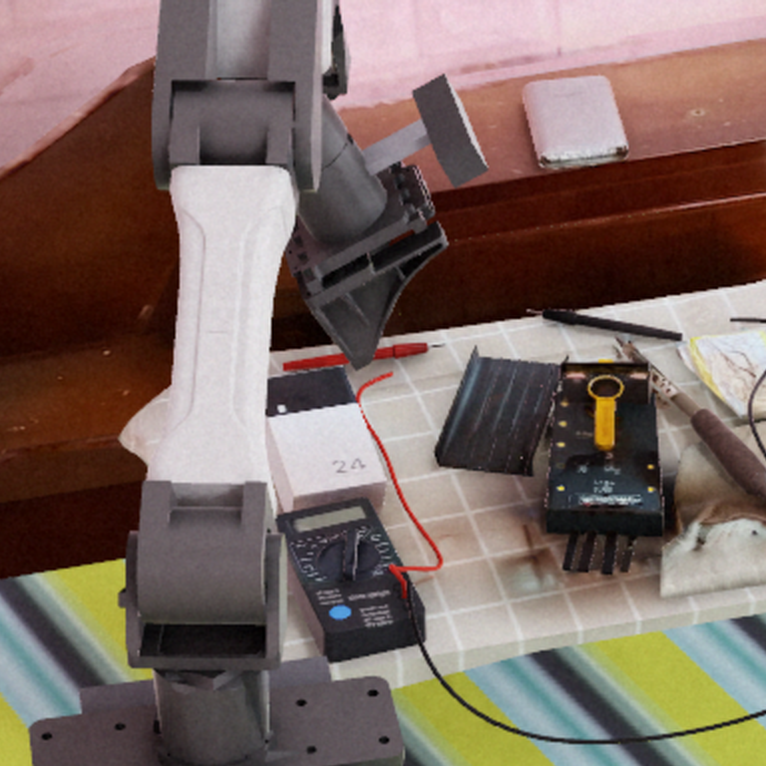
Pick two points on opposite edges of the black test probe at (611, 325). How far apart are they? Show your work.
Real size ≈ 11.3 cm
Edges: (524, 309), (681, 339)
Size in pixels = √((681 − 524)² + (339 − 309)²) = 160 px
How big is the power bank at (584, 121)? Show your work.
Real size ≈ 6.5 cm
Edges: (531, 126), (619, 118)
Size in pixels = √((619 − 531)² + (126 − 118)²) = 88 px
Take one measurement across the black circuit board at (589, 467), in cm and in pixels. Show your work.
Real size ≈ 7.1 cm
Edges: (548, 467), (659, 467)
Size in pixels = 659 − 548 = 111 px
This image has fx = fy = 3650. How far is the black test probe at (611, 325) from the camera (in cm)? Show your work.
Distance from the camera = focal length × real size ÷ size in pixels = 3650 × 11.3 ÷ 160 = 257.8 cm
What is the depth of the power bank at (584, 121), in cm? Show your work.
Distance from the camera = focal length × real size ÷ size in pixels = 3650 × 6.5 ÷ 88 = 269.6 cm
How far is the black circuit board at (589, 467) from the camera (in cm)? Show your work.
Distance from the camera = focal length × real size ÷ size in pixels = 3650 × 7.1 ÷ 111 = 233.5 cm
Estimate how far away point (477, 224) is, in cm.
264.5
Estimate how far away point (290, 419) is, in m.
2.361
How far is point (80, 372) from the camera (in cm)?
273.2
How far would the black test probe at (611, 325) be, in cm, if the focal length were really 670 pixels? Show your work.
Distance from the camera = focal length × real size ÷ size in pixels = 670 × 11.3 ÷ 160 = 47.3 cm
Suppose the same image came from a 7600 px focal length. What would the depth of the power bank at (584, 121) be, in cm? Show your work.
Distance from the camera = focal length × real size ÷ size in pixels = 7600 × 6.5 ÷ 88 = 561.4 cm
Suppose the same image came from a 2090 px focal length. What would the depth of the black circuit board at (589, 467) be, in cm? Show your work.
Distance from the camera = focal length × real size ÷ size in pixels = 2090 × 7.1 ÷ 111 = 133.7 cm
